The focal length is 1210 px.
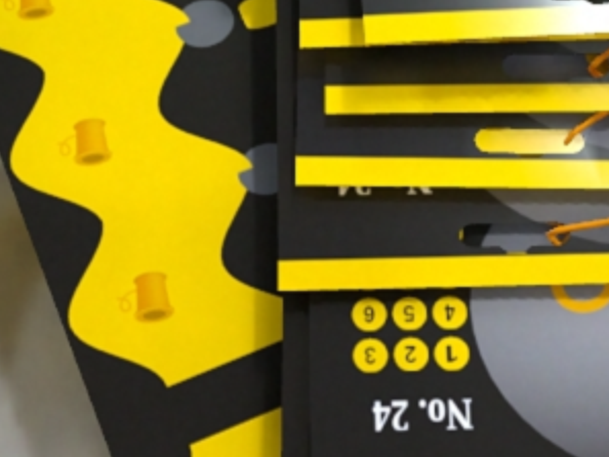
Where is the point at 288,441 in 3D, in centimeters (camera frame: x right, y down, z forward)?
(-0.4, 4.9, 27.9)

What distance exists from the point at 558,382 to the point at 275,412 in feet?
0.229

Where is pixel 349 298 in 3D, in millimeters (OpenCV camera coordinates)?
(11, 17, 288)

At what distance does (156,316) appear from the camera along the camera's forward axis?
1.004 feet

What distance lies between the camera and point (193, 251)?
1.021ft

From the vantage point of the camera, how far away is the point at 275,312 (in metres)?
0.305

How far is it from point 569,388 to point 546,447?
15mm

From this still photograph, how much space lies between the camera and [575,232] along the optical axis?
0.945 feet

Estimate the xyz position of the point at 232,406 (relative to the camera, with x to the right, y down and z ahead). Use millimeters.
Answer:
(-18, 44, 298)

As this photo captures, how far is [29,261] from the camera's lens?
0.356m

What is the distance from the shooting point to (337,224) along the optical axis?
0.291 metres

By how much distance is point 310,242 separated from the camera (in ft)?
0.950

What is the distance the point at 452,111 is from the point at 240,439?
0.313ft

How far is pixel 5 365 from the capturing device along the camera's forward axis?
13.62 inches

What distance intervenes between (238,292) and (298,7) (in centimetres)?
7.4

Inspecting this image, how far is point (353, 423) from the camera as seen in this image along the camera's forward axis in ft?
0.911

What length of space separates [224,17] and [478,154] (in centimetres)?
8.5
